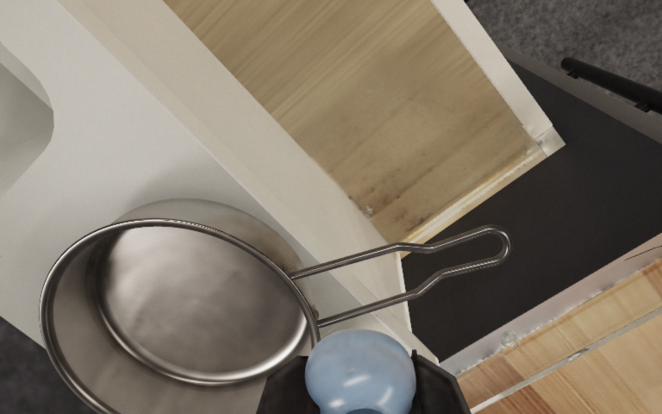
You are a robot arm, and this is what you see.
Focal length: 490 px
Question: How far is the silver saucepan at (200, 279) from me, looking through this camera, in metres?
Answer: 0.190m

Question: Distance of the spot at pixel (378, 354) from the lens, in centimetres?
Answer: 9.8cm

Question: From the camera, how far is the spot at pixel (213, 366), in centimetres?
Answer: 20.9cm

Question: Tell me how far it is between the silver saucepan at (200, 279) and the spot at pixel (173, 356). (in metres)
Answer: 0.043m

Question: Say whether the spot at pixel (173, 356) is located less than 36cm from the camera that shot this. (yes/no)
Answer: Yes

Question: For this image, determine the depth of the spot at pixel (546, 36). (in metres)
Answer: 0.707m

